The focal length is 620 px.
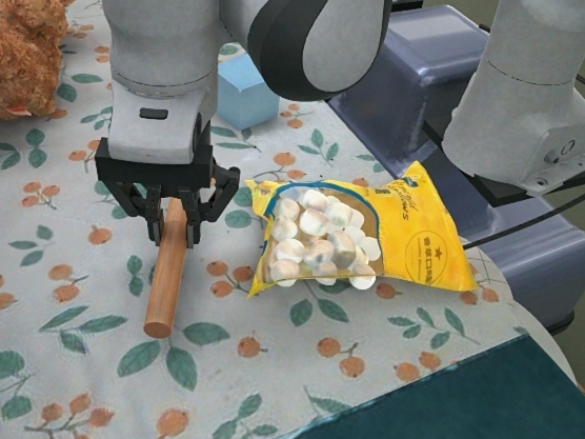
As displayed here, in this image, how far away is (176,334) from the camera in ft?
1.994

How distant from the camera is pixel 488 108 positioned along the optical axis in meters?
0.760

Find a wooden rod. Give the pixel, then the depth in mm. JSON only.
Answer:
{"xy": [169, 252], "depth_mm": 622}

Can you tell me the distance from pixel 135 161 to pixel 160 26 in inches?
4.03

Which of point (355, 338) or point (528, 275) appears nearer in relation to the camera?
point (355, 338)

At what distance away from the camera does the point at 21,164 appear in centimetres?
75.8

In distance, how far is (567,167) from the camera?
0.825m

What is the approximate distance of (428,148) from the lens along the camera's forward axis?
1041 mm

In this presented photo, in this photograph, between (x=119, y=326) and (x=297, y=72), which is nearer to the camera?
(x=297, y=72)

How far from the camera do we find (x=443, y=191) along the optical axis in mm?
1133

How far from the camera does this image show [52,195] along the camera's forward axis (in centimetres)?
72.6

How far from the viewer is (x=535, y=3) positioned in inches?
26.18

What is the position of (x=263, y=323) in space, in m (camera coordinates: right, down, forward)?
(-0.029, 0.104, 0.627)

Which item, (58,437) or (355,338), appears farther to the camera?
(355,338)

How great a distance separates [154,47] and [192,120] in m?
0.060

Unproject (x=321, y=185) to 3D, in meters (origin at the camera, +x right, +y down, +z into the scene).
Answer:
(0.032, -0.037, 0.686)

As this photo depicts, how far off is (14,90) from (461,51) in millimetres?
666

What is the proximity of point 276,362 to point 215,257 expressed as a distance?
5.76 inches
